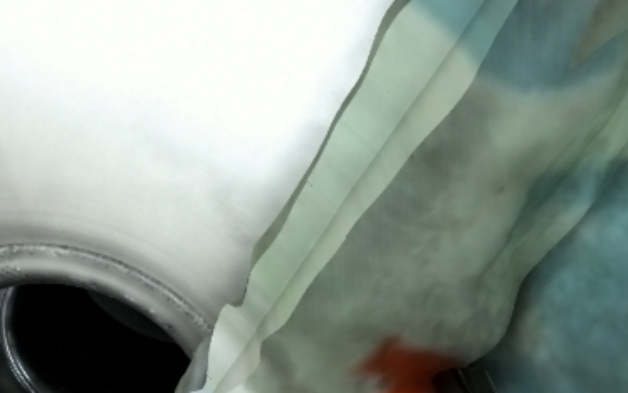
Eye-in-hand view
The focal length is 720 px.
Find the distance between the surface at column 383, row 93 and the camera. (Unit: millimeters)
124 mm

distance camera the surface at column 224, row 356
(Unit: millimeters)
154 mm

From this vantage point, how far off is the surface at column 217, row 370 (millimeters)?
155 mm

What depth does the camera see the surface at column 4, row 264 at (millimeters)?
199 mm

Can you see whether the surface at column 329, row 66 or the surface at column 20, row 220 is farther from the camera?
The surface at column 20, row 220

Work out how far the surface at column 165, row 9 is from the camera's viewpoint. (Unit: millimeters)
168 mm

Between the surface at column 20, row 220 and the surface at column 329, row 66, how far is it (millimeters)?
94 mm

